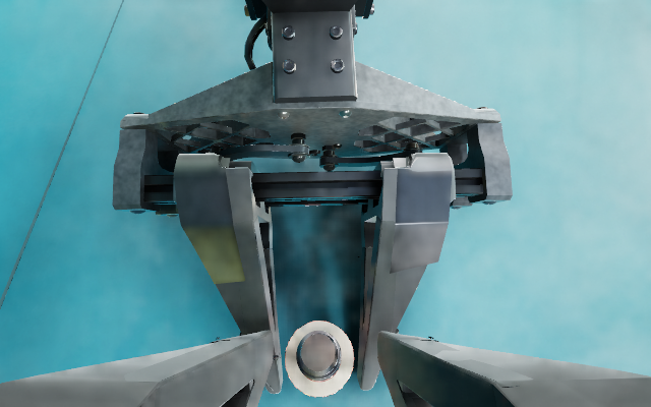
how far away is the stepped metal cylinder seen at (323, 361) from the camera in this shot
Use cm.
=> 9.0 centimeters
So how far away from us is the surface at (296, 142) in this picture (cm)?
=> 13.6 centimeters
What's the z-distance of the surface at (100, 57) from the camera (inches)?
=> 9.5 inches
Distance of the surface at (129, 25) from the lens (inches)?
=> 10.2 inches
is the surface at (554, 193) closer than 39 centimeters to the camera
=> Yes
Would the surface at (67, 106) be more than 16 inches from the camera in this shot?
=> No
